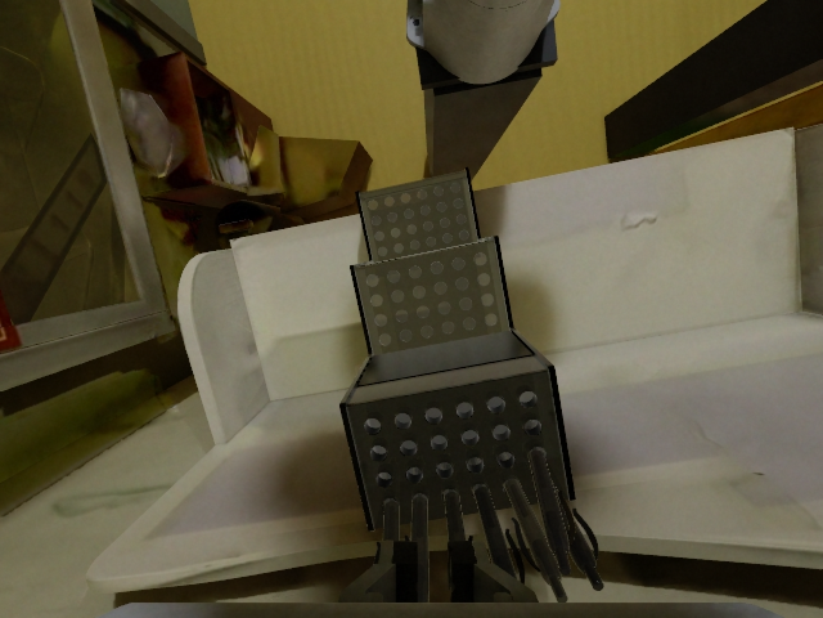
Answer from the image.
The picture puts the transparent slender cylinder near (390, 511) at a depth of 27.0 centimetres.
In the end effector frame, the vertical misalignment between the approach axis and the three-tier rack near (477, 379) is 5.3 centimetres up.
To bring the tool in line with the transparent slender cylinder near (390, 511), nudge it left.
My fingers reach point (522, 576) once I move 4.8 centimetres to the right, 3.6 centimetres down and 4.1 centimetres forward.
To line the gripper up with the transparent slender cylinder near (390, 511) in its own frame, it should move 2.2 centimetres to the left and 3.2 centimetres down.
